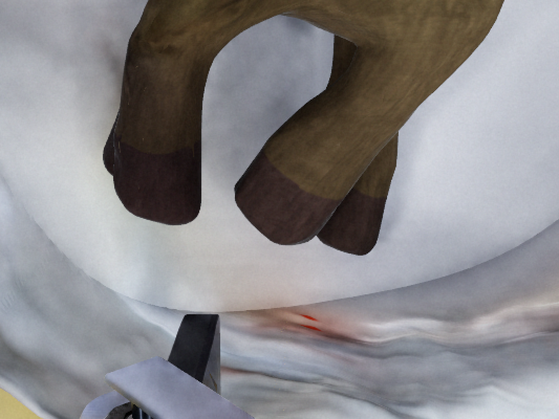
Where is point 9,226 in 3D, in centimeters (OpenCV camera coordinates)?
(-9.8, 0.6, 27.6)

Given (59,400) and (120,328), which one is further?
(120,328)

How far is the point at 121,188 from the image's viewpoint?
0.765ft

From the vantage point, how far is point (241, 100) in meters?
0.274

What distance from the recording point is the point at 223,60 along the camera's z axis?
0.887 ft

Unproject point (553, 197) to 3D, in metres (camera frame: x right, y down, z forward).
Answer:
(0.100, -0.004, 0.272)

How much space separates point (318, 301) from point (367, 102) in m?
0.092

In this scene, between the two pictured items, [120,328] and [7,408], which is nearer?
[120,328]

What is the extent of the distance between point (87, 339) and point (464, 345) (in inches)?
5.15

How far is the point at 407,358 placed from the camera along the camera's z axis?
242 millimetres

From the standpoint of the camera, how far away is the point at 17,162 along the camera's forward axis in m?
0.275

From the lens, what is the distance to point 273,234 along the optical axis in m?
0.252

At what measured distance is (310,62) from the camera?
27.0 cm

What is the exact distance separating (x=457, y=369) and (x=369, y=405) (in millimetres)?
31

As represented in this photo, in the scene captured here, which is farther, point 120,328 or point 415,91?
point 120,328

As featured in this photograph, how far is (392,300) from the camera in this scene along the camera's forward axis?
276 mm

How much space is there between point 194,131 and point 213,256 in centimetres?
7.3

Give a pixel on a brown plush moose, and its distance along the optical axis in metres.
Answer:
[394,45], 0.216 metres
